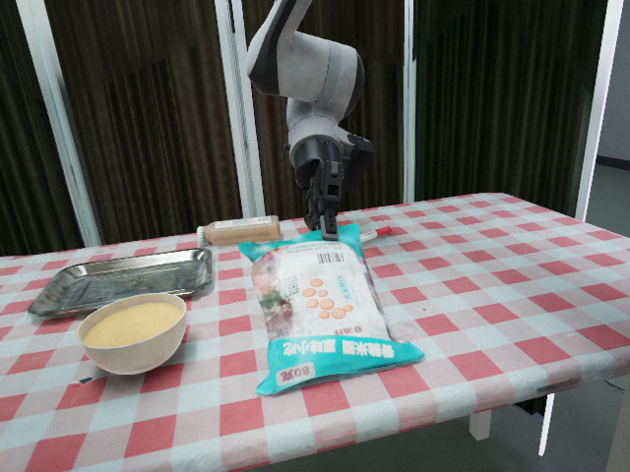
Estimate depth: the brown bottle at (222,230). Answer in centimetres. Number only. 79.9
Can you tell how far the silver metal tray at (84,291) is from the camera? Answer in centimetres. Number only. 66.2
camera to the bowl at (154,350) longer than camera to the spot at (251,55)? Nope
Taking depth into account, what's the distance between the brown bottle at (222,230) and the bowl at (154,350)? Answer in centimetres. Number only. 38.6
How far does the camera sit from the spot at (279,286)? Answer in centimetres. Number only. 50.7
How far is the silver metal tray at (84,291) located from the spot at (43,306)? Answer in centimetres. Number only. 6.3
